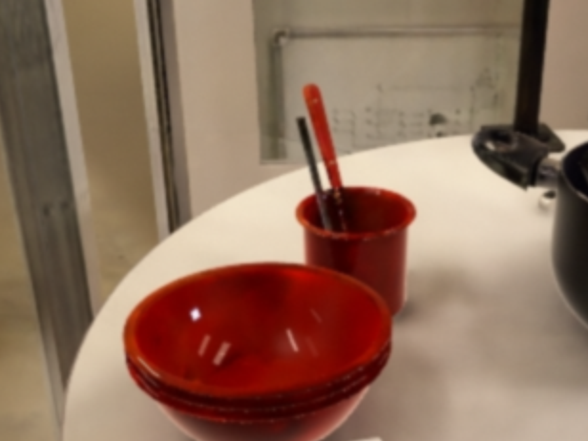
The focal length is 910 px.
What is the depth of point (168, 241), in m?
0.818
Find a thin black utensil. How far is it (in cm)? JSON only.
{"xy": [312, 170], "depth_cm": 70.9}
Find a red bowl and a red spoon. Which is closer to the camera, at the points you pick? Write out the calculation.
Red bowl: at (256, 314), depth: about 62.9 cm
Red spoon: at (312, 104), depth: about 70.3 cm
Depths: 62.9 < 70.3
Closer to the camera: red bowl
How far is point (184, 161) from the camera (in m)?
2.108
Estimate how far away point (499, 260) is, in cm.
78.7
